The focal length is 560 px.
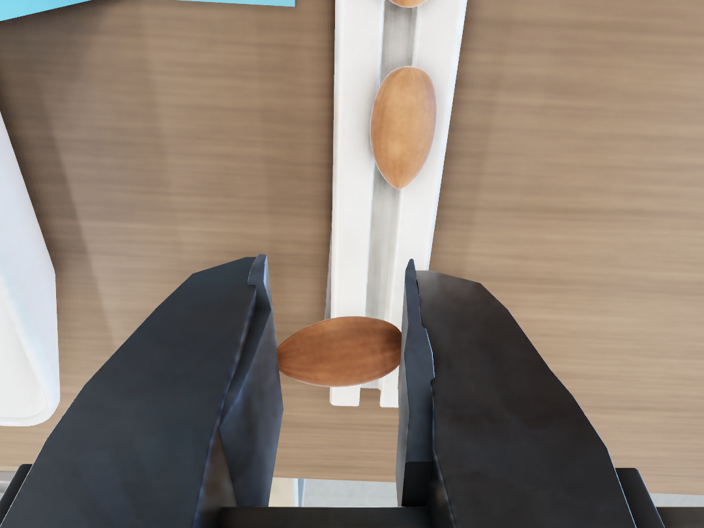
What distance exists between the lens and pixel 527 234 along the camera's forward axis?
13.3 centimetres

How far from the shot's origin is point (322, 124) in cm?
11.8

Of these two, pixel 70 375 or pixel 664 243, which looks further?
pixel 70 375

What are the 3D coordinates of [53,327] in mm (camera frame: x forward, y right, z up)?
(126, -67, -14)

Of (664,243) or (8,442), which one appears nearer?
(664,243)

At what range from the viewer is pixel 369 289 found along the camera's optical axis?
0.122 m

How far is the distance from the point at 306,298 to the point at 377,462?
74mm

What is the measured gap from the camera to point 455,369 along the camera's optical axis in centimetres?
6.0

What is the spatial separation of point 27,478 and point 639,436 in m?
0.179

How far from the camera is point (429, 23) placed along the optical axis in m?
0.085

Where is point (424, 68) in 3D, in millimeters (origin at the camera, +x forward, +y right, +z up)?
(89, 11, 31)

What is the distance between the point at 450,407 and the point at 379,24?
0.195ft

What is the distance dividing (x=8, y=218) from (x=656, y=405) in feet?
0.578

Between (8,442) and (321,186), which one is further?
(8,442)

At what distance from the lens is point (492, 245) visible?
0.441 feet

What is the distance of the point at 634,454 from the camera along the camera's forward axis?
0.181m

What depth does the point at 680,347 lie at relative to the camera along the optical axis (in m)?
0.153
